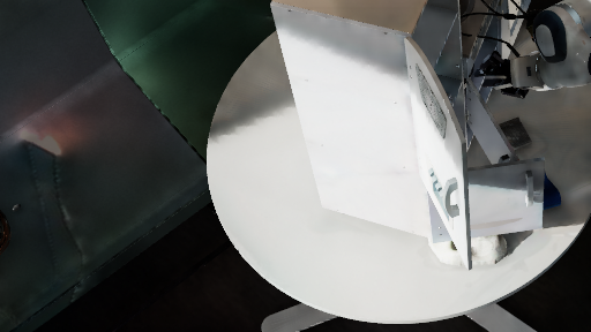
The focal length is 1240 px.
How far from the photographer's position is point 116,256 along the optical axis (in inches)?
138.20

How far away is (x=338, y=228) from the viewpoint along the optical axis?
2.992 meters

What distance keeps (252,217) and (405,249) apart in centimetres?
39.0

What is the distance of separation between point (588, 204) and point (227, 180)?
882mm

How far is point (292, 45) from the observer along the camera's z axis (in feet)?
7.897

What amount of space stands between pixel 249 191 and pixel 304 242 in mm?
206

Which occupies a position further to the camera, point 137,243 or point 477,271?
point 137,243

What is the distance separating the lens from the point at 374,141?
8.507 feet

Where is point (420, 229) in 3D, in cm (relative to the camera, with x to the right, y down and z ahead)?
(28.8, 14.7, 285.1)

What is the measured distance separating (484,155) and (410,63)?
33.08 inches

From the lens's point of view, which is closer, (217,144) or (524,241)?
(524,241)

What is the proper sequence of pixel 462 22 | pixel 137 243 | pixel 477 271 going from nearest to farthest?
pixel 462 22 → pixel 477 271 → pixel 137 243

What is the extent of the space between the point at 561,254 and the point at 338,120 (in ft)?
2.209

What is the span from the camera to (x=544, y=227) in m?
2.912

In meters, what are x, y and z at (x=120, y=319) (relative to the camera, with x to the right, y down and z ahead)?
(-0.532, 0.469, 3.772)

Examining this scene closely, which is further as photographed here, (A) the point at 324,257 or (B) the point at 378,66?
(A) the point at 324,257

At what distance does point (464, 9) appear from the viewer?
276.8cm

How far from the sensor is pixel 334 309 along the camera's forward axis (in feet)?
9.448

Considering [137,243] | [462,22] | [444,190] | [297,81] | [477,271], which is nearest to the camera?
[444,190]

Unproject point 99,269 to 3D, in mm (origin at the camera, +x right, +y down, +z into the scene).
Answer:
(-552, 292, 3498)

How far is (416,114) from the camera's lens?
239.2cm

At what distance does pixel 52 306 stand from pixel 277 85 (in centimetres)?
90.3

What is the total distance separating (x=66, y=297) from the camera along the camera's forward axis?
3486 millimetres
